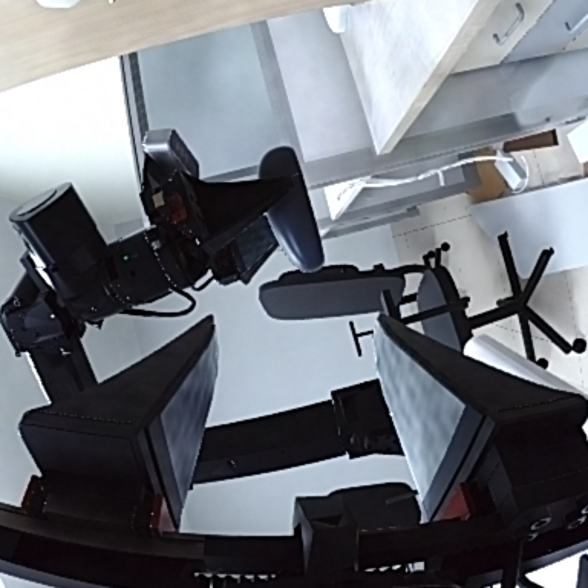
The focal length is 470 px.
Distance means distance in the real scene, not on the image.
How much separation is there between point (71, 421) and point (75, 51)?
10.60 inches

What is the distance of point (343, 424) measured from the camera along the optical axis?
0.481 metres

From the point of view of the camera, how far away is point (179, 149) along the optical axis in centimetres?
37.3

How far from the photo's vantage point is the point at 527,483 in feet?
0.279

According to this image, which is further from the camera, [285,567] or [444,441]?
[444,441]

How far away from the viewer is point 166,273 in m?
0.345

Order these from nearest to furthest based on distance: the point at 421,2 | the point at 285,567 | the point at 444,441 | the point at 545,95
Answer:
1. the point at 285,567
2. the point at 444,441
3. the point at 421,2
4. the point at 545,95

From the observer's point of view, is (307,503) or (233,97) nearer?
(307,503)

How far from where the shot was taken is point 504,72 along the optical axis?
2.591 feet

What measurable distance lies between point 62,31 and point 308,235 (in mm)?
218

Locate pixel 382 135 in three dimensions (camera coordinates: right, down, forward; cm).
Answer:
(14.7, -25.4, 72.4)

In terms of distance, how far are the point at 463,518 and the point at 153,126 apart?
86.8 centimetres

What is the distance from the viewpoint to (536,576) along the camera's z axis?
0.384m

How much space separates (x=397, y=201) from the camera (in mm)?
2038

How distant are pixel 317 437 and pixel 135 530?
16.15 inches

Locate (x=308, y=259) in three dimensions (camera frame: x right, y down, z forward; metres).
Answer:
(0.010, -0.025, 0.338)

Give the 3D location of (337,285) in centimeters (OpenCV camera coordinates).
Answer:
(15.6, -2.9, 167.9)

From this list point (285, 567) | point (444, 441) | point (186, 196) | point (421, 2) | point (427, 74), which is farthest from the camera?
point (427, 74)

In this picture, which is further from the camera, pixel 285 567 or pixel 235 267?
pixel 235 267

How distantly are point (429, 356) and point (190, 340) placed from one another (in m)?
0.068

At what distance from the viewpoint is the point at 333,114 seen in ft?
2.629

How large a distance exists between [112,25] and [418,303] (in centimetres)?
186.3

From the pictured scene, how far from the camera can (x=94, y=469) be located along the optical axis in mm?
95
